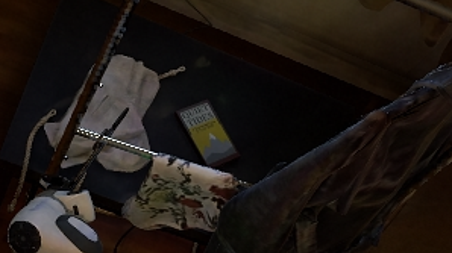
| range to the clothes rack at 423,5 | 1.55 metres |
| the book at 202,135 major axis length | 0.19 metres |
| direct distance the clothes rack at 423,5–the floral cloth at 169,190 | 0.89 metres |
| the book at 202,135 z-depth | 2.66 metres |
